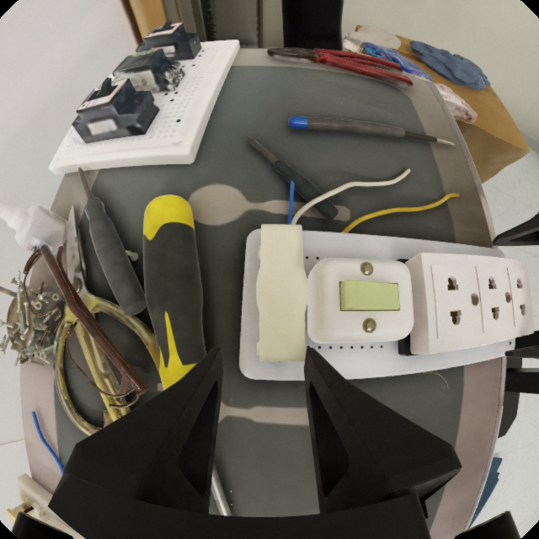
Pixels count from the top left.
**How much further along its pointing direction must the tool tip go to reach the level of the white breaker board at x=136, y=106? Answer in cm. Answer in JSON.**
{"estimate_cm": 13.5}

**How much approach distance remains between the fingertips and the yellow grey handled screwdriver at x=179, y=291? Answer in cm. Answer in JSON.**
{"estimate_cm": 3.7}

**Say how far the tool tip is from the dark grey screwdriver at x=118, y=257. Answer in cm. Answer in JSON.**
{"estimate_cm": 12.3}

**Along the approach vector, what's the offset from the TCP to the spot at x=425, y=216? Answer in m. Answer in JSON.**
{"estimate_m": 0.104}

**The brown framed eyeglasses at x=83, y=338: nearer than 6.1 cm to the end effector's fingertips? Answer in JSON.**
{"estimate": false}

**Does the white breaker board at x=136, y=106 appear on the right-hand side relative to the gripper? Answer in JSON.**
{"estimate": false}

